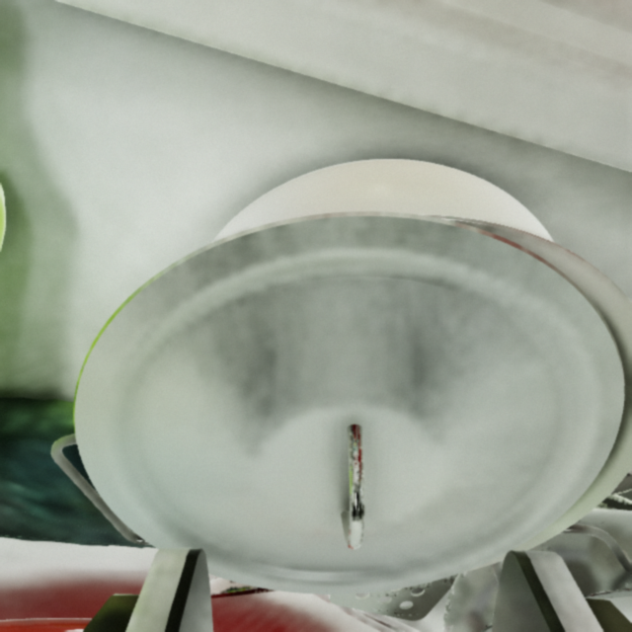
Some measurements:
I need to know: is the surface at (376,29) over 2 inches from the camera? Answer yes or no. Yes.
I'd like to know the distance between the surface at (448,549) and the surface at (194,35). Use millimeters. 112 millimeters.
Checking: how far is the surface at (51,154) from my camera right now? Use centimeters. 10.5 centimeters.
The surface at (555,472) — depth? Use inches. 4.1 inches.
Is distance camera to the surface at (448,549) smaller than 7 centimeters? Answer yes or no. No.
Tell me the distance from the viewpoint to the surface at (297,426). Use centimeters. 8.8 centimeters.
